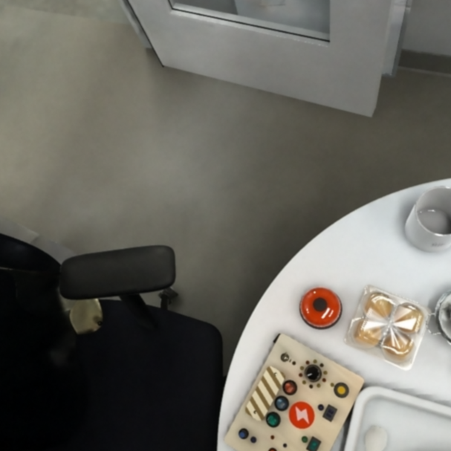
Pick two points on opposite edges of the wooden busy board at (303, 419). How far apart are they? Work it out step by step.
True size ~ 14.9 cm
Edges: (249, 392), (337, 436)
Apparent size = sqrt((337 - 249)**2 + (436 - 392)**2) = 98 px
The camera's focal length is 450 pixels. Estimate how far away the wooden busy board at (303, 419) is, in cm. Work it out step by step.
Distance = focal length * true size / apparent size = 450 * 14.9 / 98 = 68.4 cm
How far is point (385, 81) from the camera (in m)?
1.676
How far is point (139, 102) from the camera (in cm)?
186.2
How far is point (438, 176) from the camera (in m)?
1.537
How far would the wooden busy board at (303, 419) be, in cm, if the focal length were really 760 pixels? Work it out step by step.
Distance = focal length * true size / apparent size = 760 * 14.9 / 98 = 115.6 cm
